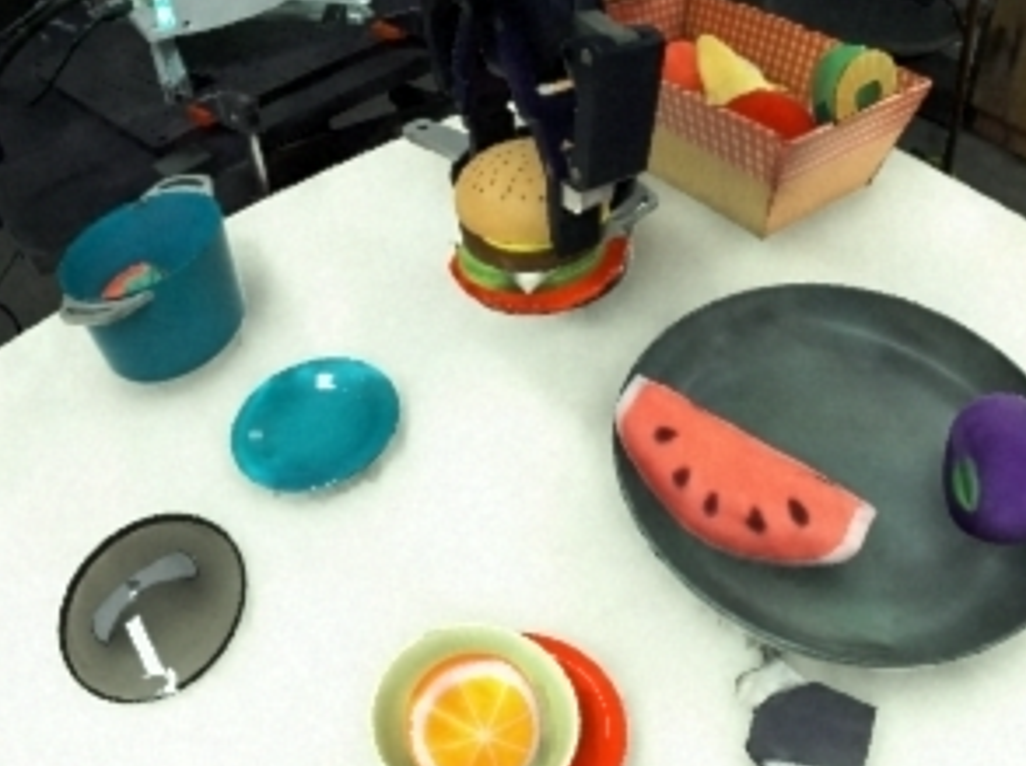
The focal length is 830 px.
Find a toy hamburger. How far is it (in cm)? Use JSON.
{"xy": [509, 218], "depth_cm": 31.4}
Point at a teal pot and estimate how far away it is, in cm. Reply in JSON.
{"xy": [155, 344], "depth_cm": 44.0}
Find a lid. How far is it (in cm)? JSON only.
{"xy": [180, 610], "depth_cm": 36.0}
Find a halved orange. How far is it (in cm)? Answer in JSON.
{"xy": [481, 711], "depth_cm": 29.6}
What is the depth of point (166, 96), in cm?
62.9
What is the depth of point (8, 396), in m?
0.46
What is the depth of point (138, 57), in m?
0.72
